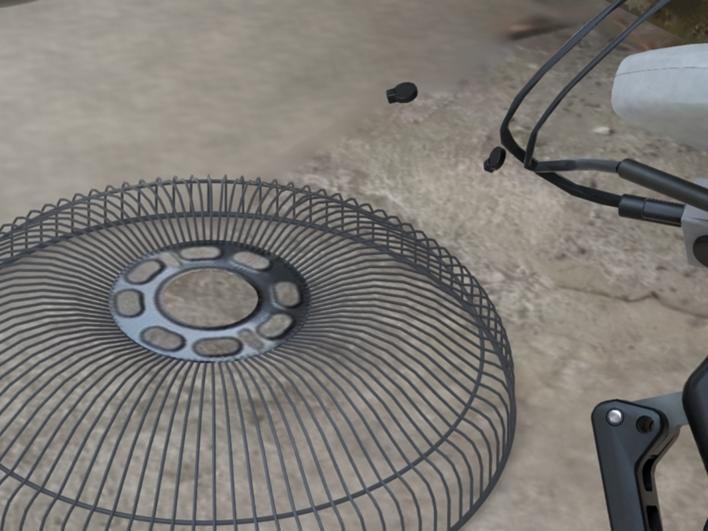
So how far away from us is pixel (529, 89) in this picture?
1. 93 cm 2. 58 cm
-> 2
Camera-to-pixel (223, 257) range?
1. 54 cm 2. 80 cm
-> 2
Depth reading at pixel (168, 235)?
1. 81 cm 2. 164 cm
-> 1
Could you tell me how far apart pixel (529, 89) and pixel (260, 347) really are?
1. 43 cm 2. 22 cm
-> 2
Do you think pixel (651, 419) or pixel (139, 284) is closer to the camera?
1. pixel (139, 284) 2. pixel (651, 419)
-> 2
